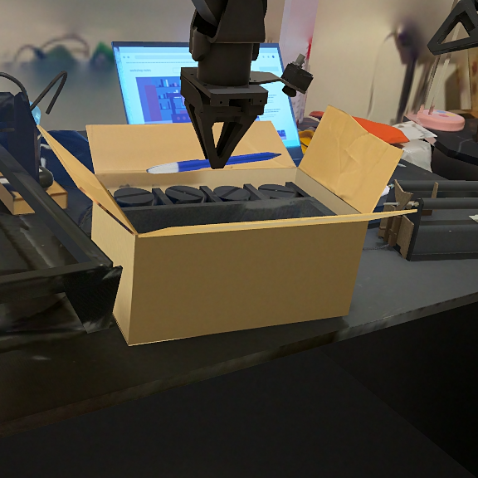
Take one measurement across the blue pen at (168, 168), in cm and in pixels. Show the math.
Actual span ~ 7.4 cm
Opposite edges: (146, 171), (209, 163)
Span in pixels = sqrt((209 - 146)**2 + (171 - 163)**2) = 64 px
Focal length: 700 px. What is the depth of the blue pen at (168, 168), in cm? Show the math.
Distance = focal length * actual span / span in pixels = 700 * 7.4 / 64 = 80.9 cm
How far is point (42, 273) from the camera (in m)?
0.712
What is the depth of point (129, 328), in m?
0.747
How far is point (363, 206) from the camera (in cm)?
83.0
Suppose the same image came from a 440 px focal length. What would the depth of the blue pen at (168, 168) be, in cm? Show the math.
Distance = focal length * actual span / span in pixels = 440 * 7.4 / 64 = 50.9 cm
